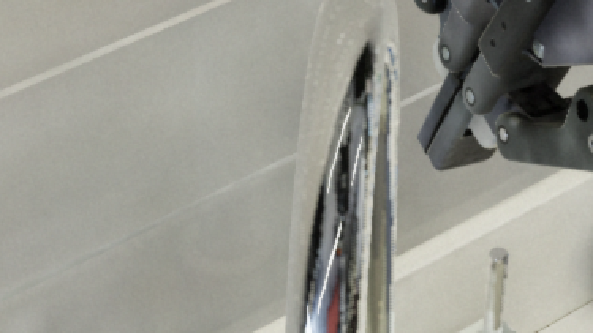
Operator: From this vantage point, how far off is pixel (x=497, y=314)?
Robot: 954 mm
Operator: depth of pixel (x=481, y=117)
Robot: 558 mm
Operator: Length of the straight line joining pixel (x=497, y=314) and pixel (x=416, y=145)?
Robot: 95 mm
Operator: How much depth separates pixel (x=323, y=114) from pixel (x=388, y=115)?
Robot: 169 mm
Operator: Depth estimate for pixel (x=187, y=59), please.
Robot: 825 mm
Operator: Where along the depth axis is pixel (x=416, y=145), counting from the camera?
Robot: 953 mm
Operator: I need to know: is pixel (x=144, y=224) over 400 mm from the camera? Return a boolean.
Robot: true
